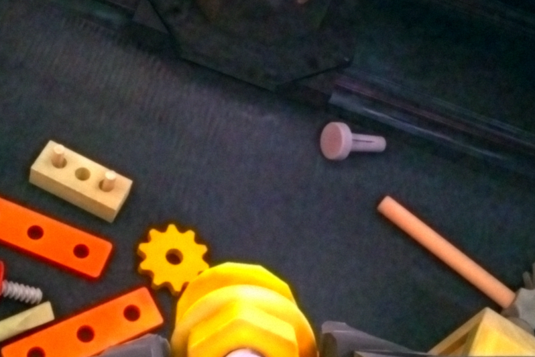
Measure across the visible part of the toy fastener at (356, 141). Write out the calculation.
True size ≈ 5.9 cm
Endpoints: (320, 141), (385, 141)
Apparent size = 385 − 320 = 65 px
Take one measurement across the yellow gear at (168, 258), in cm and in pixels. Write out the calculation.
True size ≈ 4.6 cm
Endpoints: (149, 275), (194, 236)
Apparent size = √((194 − 149)² + (275 − 236)²) = 60 px
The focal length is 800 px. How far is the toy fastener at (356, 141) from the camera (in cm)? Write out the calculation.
Depth = focal length × true size / apparent size = 800 × 5.9 / 65 = 72.6 cm
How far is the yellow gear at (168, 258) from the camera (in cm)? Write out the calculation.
Depth = focal length × true size / apparent size = 800 × 4.6 / 60 = 61.3 cm
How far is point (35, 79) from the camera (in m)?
0.668
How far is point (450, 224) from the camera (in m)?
0.690
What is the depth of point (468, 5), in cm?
85.4
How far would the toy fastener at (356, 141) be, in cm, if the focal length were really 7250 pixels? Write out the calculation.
Depth = focal length × true size / apparent size = 7250 × 5.9 / 65 = 658.1 cm
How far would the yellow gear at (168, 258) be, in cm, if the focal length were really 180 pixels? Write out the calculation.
Depth = focal length × true size / apparent size = 180 × 4.6 / 60 = 13.8 cm
